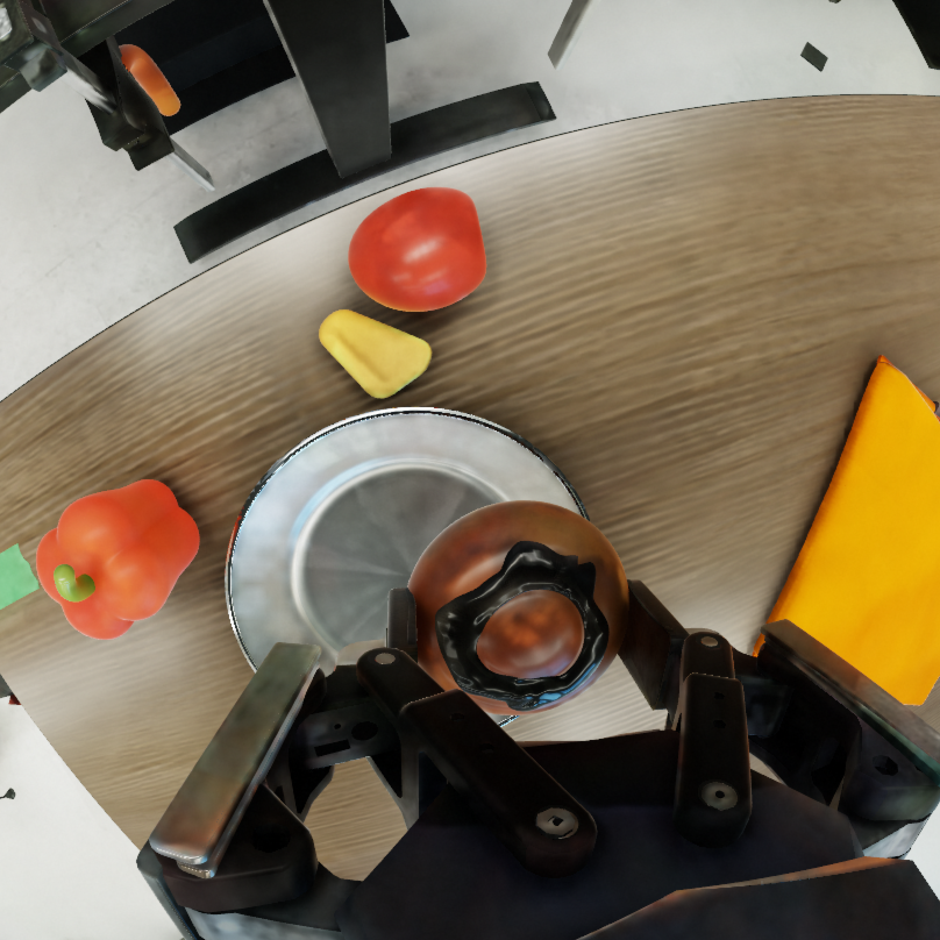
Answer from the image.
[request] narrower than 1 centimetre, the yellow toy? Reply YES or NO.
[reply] NO
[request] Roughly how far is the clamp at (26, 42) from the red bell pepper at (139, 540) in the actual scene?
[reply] 17.8 centimetres
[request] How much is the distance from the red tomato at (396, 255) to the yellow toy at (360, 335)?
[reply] 3.9 centimetres
